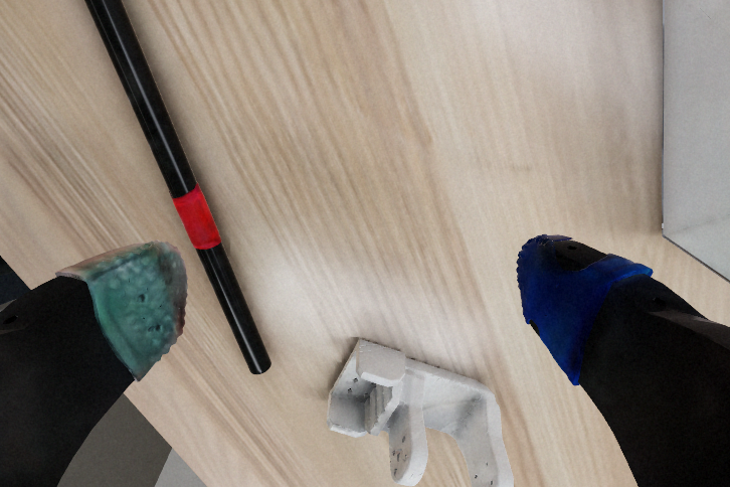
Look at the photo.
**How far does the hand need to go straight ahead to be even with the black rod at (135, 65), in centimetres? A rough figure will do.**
The black rod at (135, 65): 8 cm.

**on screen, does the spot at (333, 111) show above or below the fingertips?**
In the photo, the spot at (333, 111) is above the fingertips.

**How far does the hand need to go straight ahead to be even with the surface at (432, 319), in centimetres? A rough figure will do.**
The surface at (432, 319): 7 cm.

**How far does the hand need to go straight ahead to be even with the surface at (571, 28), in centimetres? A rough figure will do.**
The surface at (571, 28): 10 cm.

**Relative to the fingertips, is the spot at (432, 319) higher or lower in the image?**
In the image, the spot at (432, 319) appears lower than the fingertips.

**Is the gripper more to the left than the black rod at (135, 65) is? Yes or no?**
No.

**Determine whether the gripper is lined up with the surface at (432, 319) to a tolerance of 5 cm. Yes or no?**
No.

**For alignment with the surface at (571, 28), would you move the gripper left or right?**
Should be right.

